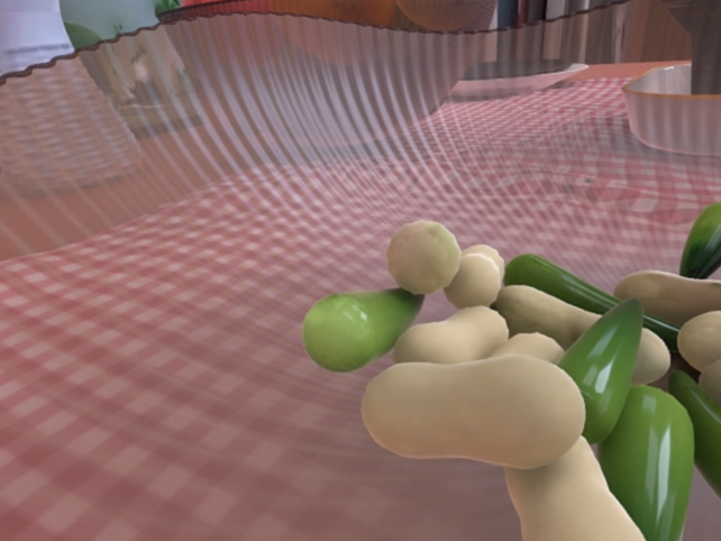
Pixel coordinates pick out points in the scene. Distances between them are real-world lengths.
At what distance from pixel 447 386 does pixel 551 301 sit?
58 millimetres

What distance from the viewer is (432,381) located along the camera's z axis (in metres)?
0.071

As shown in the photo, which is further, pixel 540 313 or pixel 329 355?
pixel 540 313

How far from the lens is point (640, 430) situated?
0.245 feet

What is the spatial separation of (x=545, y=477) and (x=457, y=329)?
0.125 ft

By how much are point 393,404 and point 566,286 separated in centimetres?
7.3

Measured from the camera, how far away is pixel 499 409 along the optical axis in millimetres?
61

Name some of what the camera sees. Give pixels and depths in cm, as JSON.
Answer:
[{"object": "pepper", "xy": [365, 336], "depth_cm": 8.2}]

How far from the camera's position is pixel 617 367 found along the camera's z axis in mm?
81

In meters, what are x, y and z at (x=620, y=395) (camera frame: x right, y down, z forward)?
(0.046, 0.022, 0.078)

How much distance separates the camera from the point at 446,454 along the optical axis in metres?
0.069

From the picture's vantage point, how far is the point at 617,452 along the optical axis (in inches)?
2.89

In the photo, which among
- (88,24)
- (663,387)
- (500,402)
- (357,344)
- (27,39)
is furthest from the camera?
(88,24)

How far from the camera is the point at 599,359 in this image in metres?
0.081

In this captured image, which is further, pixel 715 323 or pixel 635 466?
pixel 715 323

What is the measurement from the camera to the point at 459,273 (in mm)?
112

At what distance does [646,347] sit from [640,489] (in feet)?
0.138

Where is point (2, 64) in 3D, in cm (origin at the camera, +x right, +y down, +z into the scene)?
(-25.7, -14.8, 33.9)
